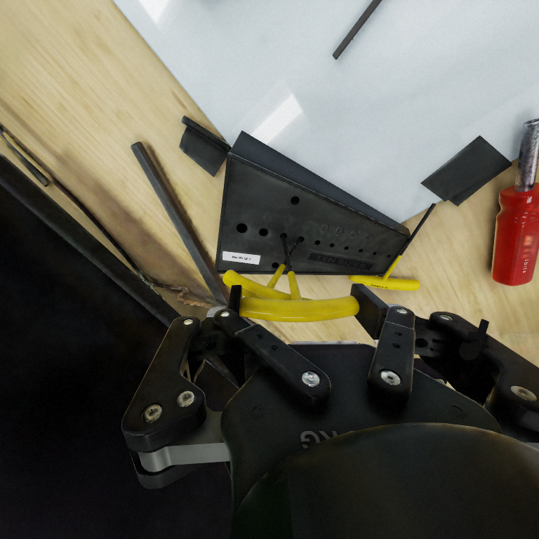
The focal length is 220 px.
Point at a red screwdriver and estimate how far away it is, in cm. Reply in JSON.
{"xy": [514, 269], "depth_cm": 21.4}
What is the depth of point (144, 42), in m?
0.195
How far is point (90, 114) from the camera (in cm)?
23.6
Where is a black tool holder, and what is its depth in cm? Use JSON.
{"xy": [351, 225], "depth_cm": 22.0}
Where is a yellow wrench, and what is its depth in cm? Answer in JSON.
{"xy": [348, 304], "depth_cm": 14.5}
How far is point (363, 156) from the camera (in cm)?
20.7
